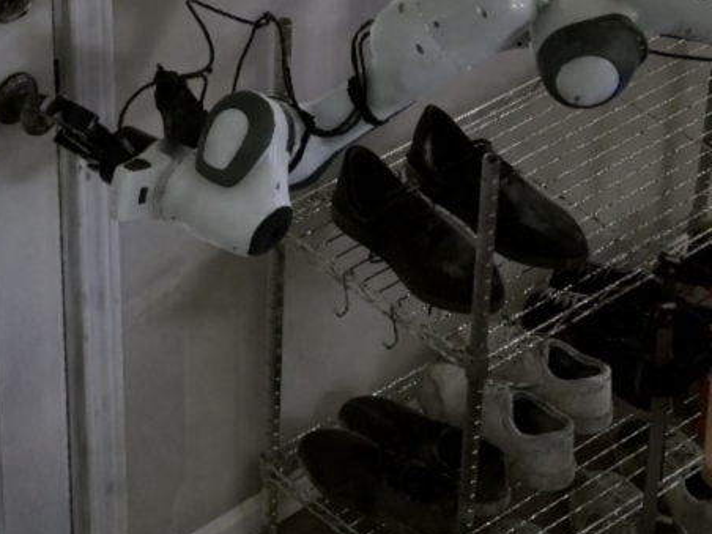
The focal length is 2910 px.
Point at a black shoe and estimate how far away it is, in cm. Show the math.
Position in the image: (333, 467)
Edges: (367, 516), (399, 453)
Apparent size = sqrt((399 - 367)^2 + (516 - 453)^2) = 71 px
Physical size: about 9.9 cm
Distance from the camera = focal length * physical size / apparent size = 2910 * 9.9 / 71 = 405.8 cm
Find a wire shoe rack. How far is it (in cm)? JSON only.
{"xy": [276, 276], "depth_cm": 391.6}
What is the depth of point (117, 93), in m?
3.58
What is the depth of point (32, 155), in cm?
353.0
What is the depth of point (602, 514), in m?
4.17
